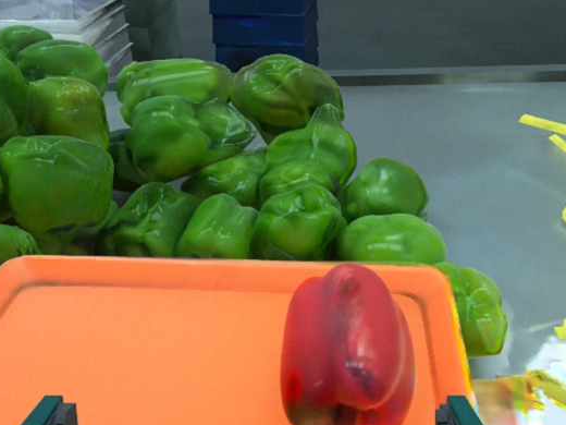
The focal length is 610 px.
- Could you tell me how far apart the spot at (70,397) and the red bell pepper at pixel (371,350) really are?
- Straight line: 16.8 centimeters.
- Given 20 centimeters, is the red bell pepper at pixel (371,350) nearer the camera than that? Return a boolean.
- false
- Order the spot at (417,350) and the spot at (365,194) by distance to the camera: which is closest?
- I'd say the spot at (417,350).
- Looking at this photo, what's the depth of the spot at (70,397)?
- About 32.1 centimeters from the camera.
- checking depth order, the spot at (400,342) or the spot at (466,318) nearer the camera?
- It looks like the spot at (400,342) is nearer.
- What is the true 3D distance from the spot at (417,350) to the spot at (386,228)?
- I'd say 17.7 centimeters.
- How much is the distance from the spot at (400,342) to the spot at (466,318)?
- It comes to 16.6 centimeters.
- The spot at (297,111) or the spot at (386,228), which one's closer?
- The spot at (386,228), by the look of it.
